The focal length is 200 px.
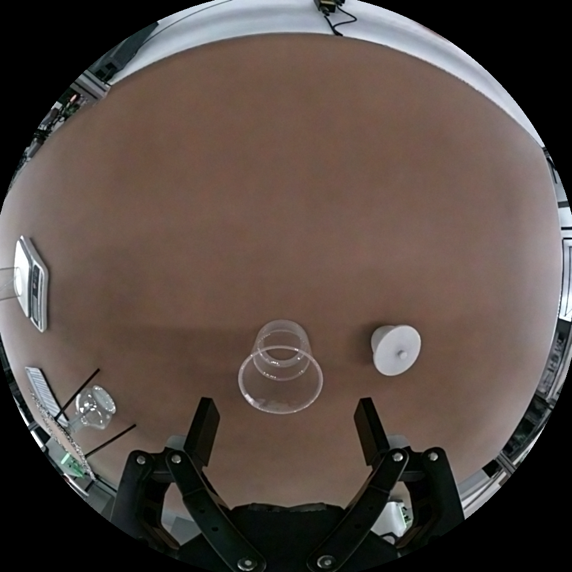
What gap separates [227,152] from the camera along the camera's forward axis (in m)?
0.176

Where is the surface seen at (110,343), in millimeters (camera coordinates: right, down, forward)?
(-249, 81, 204)

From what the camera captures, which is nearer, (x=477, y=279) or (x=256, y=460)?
(x=477, y=279)

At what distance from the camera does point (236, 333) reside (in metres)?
0.199

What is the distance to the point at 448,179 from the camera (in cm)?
17.6

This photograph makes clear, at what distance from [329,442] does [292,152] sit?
0.359 m

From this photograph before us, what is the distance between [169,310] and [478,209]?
0.421m

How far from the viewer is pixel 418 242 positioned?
0.187m

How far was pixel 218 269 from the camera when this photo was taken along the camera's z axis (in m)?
0.191

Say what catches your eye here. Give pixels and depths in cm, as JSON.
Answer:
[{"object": "white crucible lid", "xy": [390, 354], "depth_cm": 15.9}, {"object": "clear beaker", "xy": [286, 358], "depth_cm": 17.2}, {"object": "clear glass alcohol lamp", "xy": [93, 409], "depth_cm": 16.6}]

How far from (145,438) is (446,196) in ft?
1.940

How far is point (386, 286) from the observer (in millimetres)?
193

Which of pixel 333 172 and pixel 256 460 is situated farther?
pixel 256 460

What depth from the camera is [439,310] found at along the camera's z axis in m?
0.196

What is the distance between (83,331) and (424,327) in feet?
1.601

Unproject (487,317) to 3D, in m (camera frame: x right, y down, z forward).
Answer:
(0.307, 0.047, 0.198)

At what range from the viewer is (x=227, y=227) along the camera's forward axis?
0.186 meters

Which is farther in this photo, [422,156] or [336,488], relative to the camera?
[336,488]
